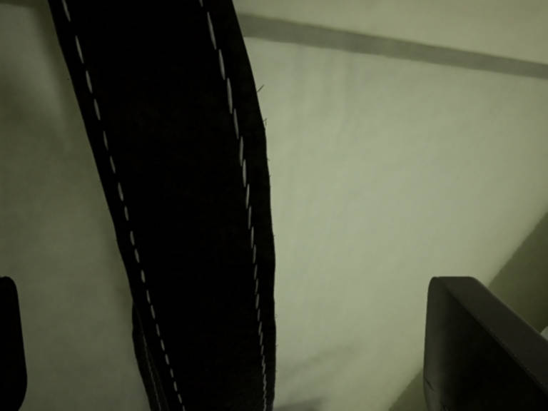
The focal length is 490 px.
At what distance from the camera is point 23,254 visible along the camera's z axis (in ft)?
0.580

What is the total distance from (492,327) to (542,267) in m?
0.447

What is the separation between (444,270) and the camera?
0.350 metres

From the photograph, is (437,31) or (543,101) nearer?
(437,31)

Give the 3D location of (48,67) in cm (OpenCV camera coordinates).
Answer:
(-6.4, -3.9, 13.8)

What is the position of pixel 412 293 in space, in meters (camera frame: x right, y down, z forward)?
(0.100, 0.064, 0.351)

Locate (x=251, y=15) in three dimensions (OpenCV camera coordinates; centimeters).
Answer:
(-0.6, -5.3, 13.5)

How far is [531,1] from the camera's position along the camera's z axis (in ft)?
0.594

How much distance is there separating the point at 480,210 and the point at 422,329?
13.8cm

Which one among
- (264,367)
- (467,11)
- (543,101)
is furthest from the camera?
(543,101)

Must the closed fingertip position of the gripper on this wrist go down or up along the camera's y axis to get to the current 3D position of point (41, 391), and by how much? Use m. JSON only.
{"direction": "down", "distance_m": 0.070}

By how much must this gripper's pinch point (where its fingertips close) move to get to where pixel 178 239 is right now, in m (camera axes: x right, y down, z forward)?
(-0.012, -0.012, 0.017)

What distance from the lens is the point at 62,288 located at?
0.196 metres

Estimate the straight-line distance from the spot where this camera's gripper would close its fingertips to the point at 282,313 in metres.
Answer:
0.210

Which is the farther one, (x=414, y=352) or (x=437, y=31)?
(x=414, y=352)

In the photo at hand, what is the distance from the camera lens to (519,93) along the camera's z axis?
25.0cm

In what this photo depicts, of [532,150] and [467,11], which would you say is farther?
[532,150]

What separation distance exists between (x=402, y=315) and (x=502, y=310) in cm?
32.6

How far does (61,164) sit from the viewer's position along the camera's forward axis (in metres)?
0.160

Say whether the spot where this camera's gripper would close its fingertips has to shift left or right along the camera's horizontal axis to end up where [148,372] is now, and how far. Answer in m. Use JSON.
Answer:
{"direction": "left", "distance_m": 0.042}

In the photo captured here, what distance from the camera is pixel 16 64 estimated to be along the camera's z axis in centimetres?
13.4

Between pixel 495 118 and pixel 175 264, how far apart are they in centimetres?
21.1

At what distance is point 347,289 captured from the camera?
30.4 cm

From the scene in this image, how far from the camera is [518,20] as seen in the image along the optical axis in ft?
0.605

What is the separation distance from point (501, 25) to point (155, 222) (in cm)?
15.6

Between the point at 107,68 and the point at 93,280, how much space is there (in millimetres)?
142

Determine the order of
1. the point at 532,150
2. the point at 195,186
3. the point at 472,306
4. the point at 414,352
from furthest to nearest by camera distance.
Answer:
the point at 414,352 > the point at 532,150 > the point at 195,186 > the point at 472,306
